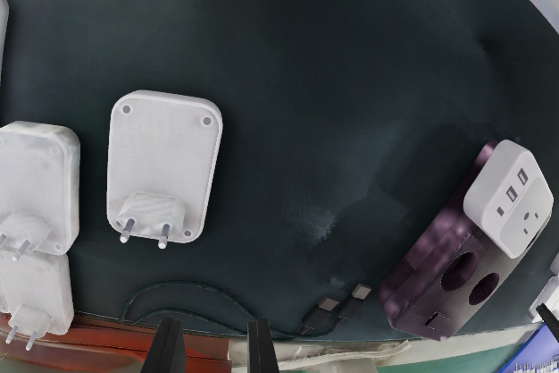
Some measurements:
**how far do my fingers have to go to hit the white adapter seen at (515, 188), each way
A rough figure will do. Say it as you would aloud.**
right eighteen centimetres, up five centimetres, forward four centimetres

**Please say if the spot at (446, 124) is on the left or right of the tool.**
right

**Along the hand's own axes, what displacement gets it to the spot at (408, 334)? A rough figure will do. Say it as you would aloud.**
right twenty centimetres, down fifteen centimetres, forward fourteen centimetres

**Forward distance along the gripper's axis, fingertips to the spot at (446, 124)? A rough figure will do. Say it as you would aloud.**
ten centimetres

